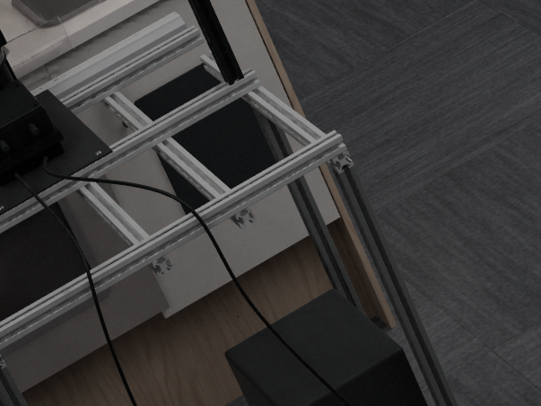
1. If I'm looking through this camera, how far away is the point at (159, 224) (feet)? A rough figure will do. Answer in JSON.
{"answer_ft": 11}
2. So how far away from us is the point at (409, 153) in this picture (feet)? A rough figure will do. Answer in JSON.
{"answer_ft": 13}
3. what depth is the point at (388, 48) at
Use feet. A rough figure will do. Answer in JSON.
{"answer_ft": 15}
